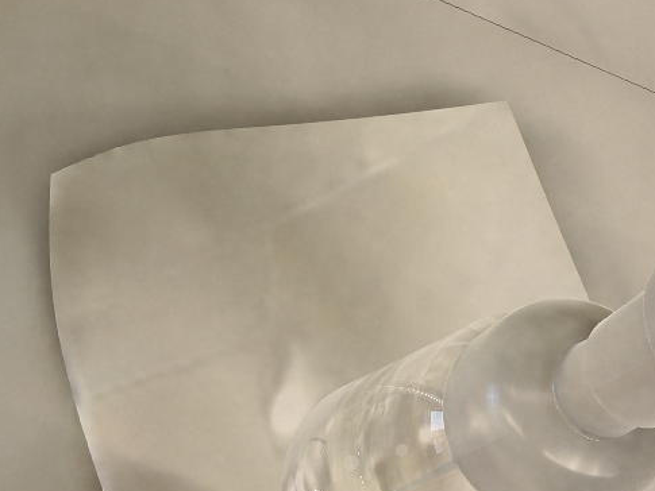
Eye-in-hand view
[request] Range to the spot at (615, 266)? (Unit: cm)
[reply] approximately 35.9 centimetres
[request] distance from camera to the spot at (343, 181)? (Unit: cm)
[reply] approximately 33.4 centimetres
[request] How far apart are the spot at (481, 82) and the spot at (343, 181) in real space, point to point? (Unit: cm)
[reply] approximately 7.6 centimetres
